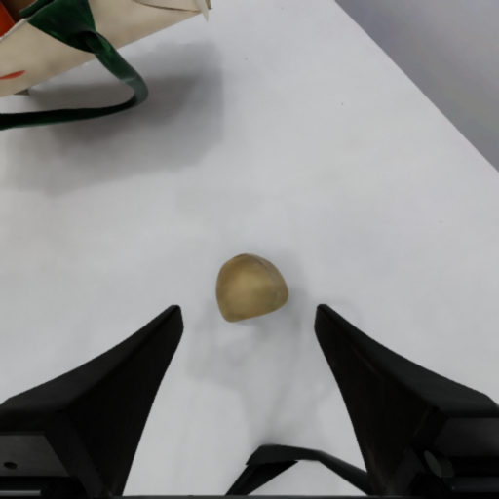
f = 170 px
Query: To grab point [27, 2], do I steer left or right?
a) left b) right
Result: a)
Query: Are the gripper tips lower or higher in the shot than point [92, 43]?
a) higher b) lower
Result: b)
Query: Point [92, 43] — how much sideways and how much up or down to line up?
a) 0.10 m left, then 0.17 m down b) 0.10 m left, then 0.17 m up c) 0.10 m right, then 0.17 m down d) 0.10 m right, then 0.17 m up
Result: b)
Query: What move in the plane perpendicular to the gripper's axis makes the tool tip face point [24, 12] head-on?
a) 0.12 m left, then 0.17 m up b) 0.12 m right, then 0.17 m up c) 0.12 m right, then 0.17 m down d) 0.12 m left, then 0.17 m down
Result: a)
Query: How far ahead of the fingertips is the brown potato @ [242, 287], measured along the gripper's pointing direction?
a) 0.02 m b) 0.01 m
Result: b)
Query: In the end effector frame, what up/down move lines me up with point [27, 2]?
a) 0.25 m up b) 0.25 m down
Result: a)
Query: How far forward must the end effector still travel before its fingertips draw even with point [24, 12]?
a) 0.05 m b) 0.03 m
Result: b)
